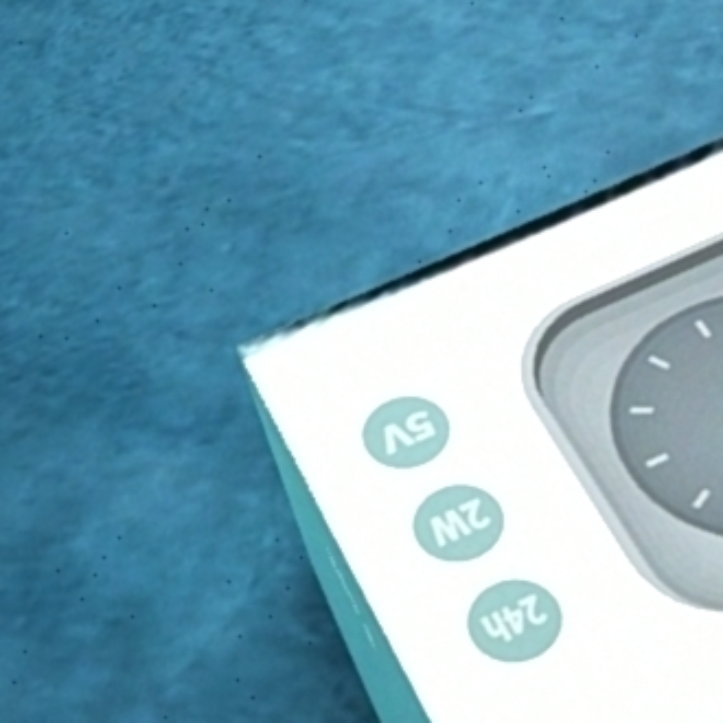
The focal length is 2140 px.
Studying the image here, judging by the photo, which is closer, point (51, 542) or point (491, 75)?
point (51, 542)

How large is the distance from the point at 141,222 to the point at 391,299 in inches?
6.70

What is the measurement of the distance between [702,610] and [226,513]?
6.98 inches

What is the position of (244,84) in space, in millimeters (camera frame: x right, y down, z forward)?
(-36, -86, 659)

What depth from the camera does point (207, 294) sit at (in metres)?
0.61

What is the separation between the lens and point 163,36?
2.218ft

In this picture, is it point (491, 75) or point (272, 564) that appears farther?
point (491, 75)

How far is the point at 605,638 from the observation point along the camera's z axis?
0.42 meters

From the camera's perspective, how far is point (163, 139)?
25.58 inches

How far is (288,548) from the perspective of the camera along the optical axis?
559mm

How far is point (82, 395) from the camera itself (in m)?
0.60

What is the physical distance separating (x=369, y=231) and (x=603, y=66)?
9.2cm

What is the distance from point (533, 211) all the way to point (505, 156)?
23 millimetres

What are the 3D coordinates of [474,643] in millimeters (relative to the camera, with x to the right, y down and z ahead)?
(22, 55, 426)

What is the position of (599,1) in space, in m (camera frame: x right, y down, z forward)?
(0.074, -0.112, 0.661)

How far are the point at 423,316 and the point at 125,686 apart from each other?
13.4 cm

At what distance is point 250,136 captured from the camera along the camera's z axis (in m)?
0.65

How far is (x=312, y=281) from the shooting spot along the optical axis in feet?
2.00

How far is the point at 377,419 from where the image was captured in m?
0.46

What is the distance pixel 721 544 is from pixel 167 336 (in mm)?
219
